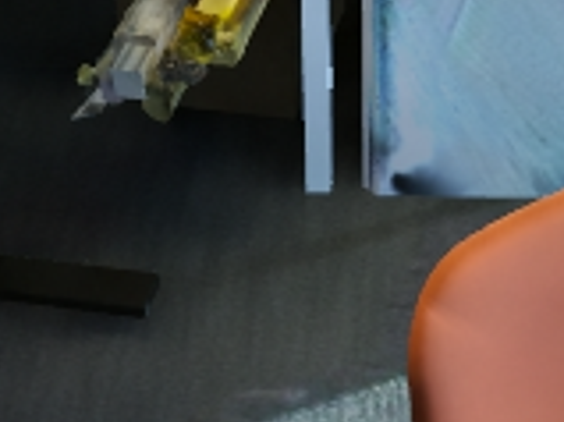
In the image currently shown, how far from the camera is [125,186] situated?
103.99 inches

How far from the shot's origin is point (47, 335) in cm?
238.5

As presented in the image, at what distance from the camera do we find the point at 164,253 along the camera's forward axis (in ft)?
8.250

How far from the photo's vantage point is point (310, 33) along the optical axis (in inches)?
97.37

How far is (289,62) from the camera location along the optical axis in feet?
8.881

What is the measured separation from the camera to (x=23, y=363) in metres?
2.342
